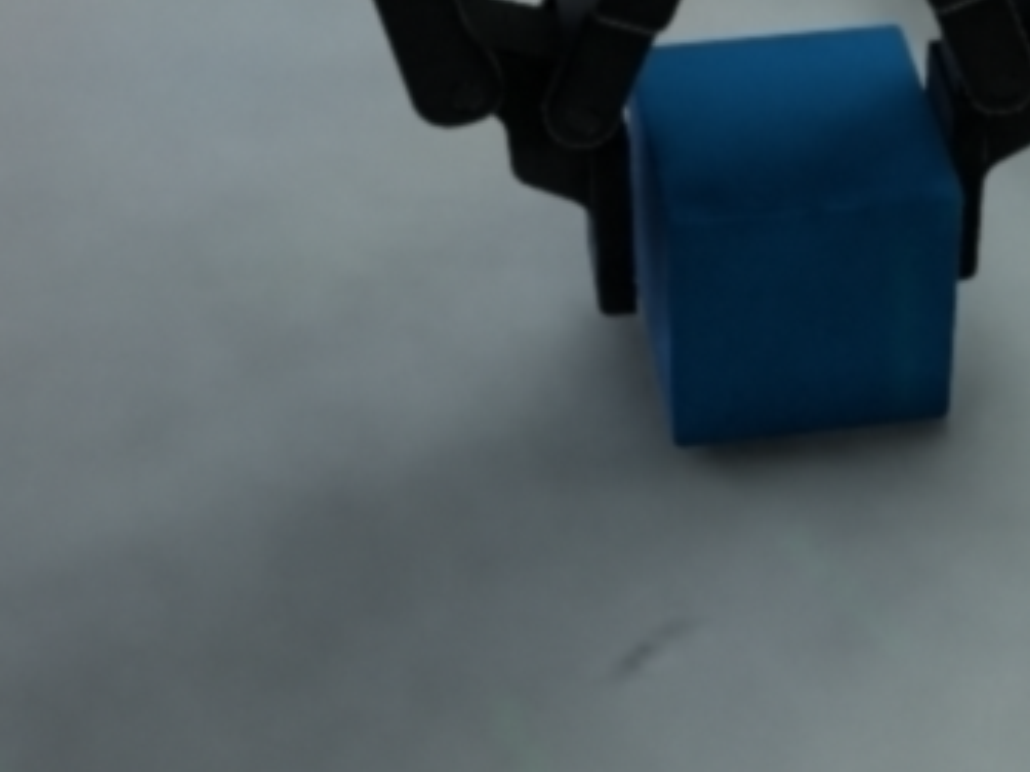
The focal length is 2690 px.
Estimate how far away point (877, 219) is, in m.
0.435
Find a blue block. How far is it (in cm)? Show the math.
Location: (745, 229)
Edge pixels: (780, 34), (817, 433)
Span in the image = sqrt((817 - 780)^2 + (433 - 34)^2) = 401 px
Physical span ≈ 6.9 cm
Depth = focal length * physical span / span in the image = 2690 * 6.9 / 401 = 46.3 cm
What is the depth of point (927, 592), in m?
0.441
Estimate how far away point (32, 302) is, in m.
0.485
